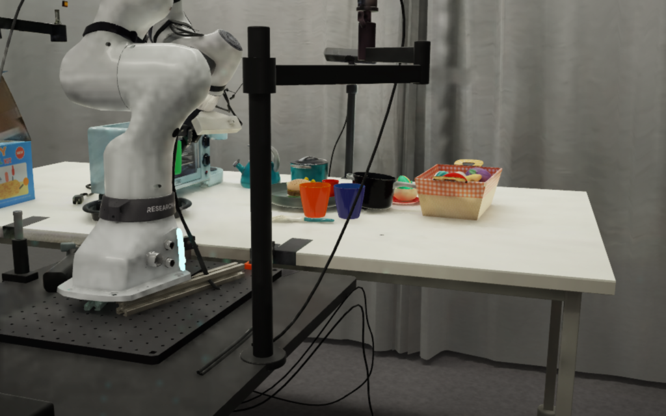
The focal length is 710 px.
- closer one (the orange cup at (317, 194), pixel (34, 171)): the orange cup at (317, 194)
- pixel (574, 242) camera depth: 153 centimetres
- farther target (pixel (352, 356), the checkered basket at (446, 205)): pixel (352, 356)
